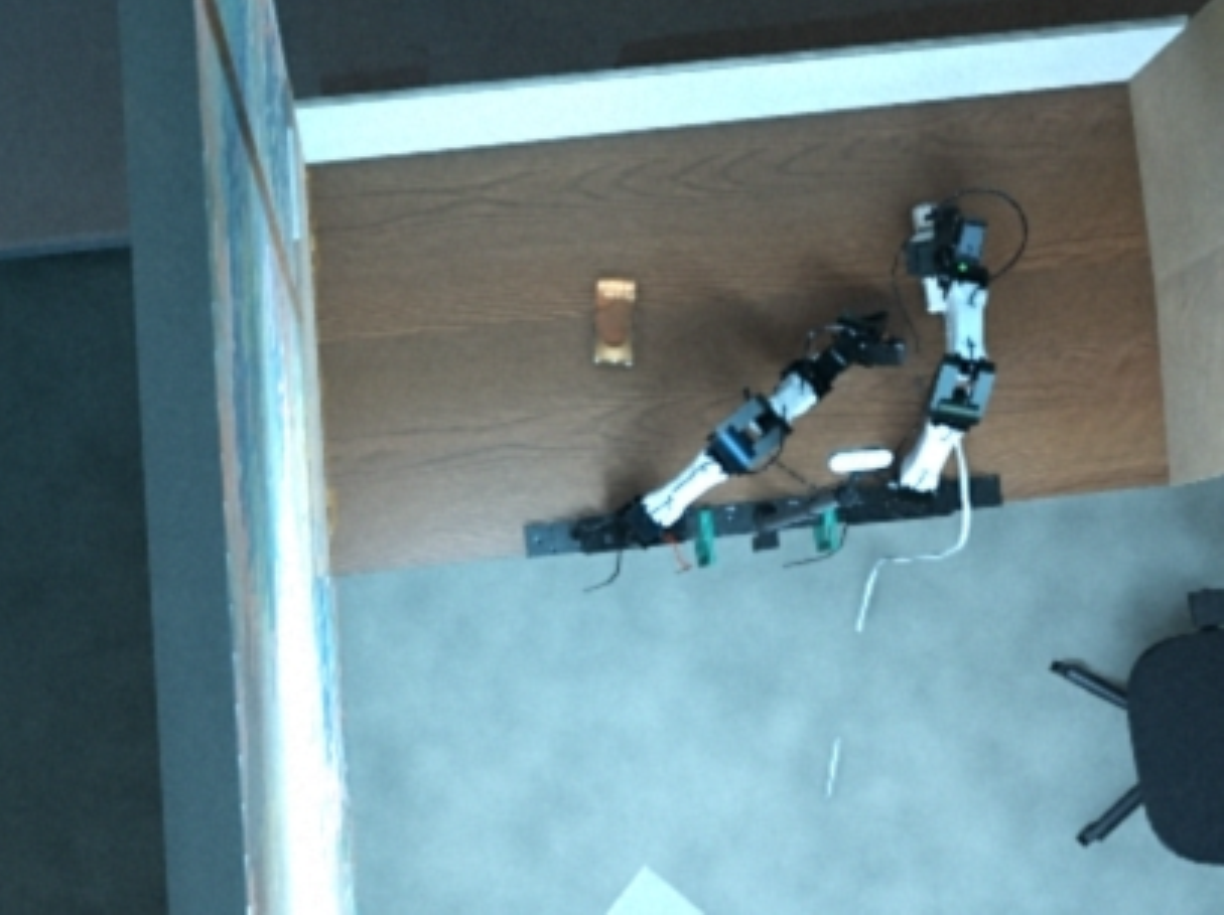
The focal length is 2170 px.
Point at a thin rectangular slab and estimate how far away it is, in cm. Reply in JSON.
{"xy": [608, 324], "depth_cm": 414.2}
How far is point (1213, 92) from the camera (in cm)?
376.3
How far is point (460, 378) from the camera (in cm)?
413.5
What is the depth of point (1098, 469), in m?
4.144
